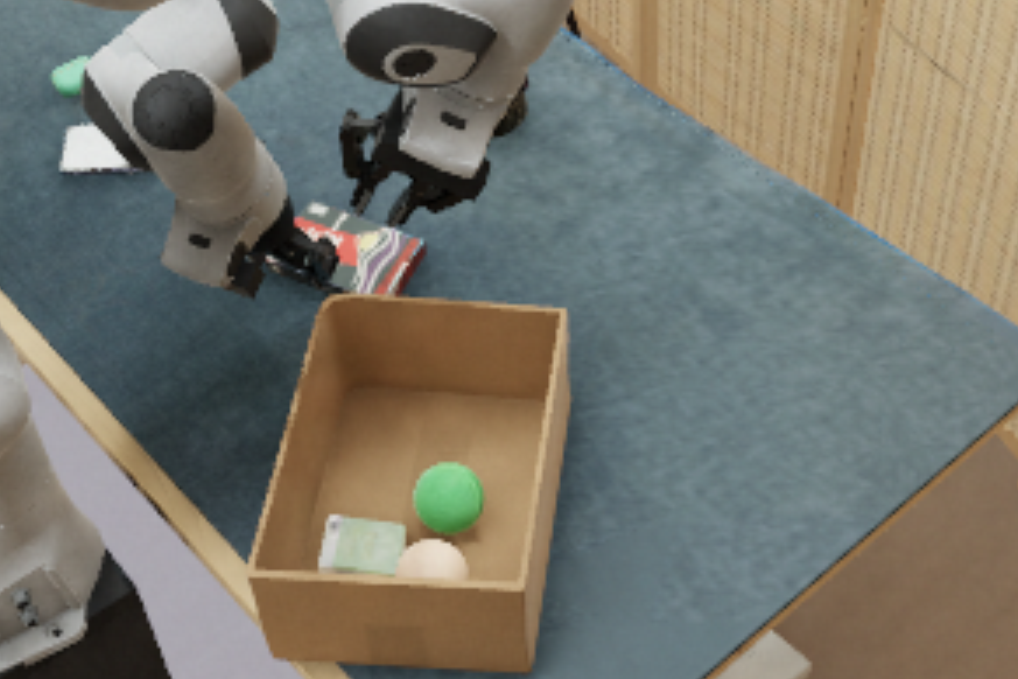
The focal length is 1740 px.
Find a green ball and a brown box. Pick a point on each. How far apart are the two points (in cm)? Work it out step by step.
Green ball: at (453, 495), depth ~ 151.3 cm
Brown box: at (390, 404), depth ~ 166.0 cm
Offset across the image ~ 8.8 cm
Depth offset = 166.0 - 151.3 = 14.7 cm
Straight-line distance = sqrt(offset across the image**2 + depth offset**2) = sqrt(8.8**2 + 14.7**2) = 17.1 cm
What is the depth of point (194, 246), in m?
1.517
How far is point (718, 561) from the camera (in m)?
1.519
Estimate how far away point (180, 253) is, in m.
1.520
